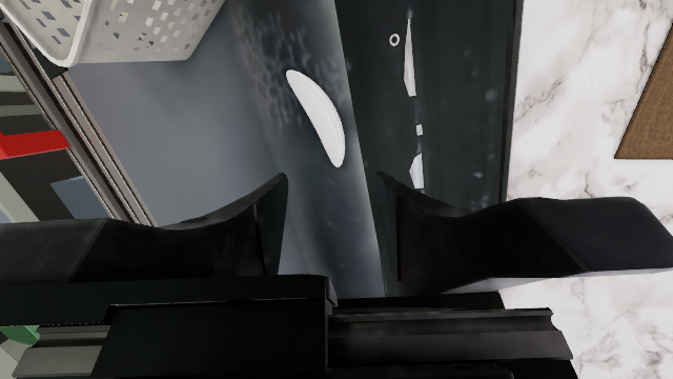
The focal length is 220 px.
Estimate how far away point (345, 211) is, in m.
0.283
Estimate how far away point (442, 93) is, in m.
0.203
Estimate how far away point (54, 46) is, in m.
0.178
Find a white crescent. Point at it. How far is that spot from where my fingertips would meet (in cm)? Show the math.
Where the fingertips would meet: pixel (330, 170), depth ≈ 14.2 cm
White crescent: pixel (304, 92), depth ≈ 22.4 cm
Forward = object depth − fingertip depth = 22.4 − 14.2 = 8.2 cm
Right of the fingertips ≈ -2.9 cm
Down from the fingertips ≈ -8.9 cm
Total distance = √(forward² + right² + down²) = √(8.2² + (-2.9)² + (-8.9)²) = 12.4 cm
